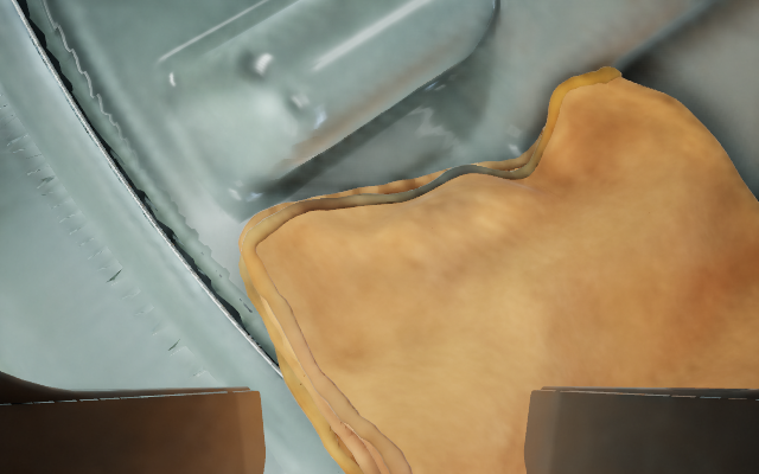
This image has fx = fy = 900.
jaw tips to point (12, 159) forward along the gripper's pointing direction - 67mm
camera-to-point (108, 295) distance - 175mm
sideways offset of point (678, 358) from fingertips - Right by 52mm
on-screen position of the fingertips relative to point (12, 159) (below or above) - Below
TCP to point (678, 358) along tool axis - 42mm
